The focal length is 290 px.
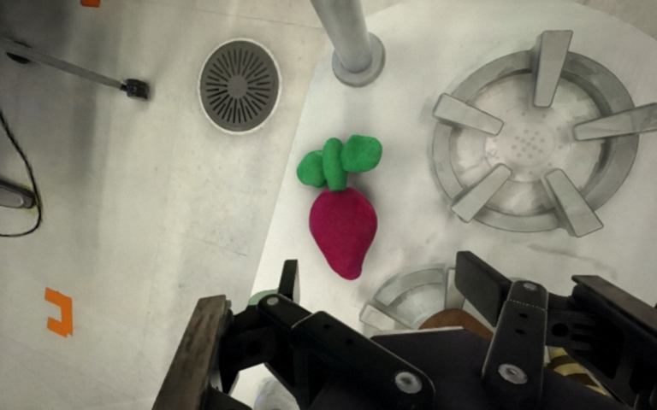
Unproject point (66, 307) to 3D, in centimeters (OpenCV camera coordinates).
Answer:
(-90.7, 35.7, 99.4)

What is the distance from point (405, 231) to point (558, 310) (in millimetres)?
141

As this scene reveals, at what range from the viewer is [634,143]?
7.54 inches

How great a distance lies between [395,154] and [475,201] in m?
0.07

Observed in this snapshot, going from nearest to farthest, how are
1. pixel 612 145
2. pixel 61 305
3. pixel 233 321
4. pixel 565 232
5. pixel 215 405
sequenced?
pixel 215 405, pixel 233 321, pixel 612 145, pixel 565 232, pixel 61 305

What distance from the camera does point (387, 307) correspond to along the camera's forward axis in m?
0.24

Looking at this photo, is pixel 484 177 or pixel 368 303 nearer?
pixel 484 177

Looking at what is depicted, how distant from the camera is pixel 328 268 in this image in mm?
265

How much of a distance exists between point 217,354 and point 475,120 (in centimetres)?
20.6

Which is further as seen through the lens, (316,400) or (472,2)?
(472,2)

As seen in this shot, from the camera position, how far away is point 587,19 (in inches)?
7.89

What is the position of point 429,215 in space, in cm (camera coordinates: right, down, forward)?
(8.4, 0.9, 23.9)

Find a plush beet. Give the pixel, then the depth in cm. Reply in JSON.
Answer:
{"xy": [348, 232], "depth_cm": 20.8}

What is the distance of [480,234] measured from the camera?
0.758 ft

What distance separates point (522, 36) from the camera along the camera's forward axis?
0.21 metres

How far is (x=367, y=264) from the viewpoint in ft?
0.84

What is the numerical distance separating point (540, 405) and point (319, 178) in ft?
0.66

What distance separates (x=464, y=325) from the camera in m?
0.19
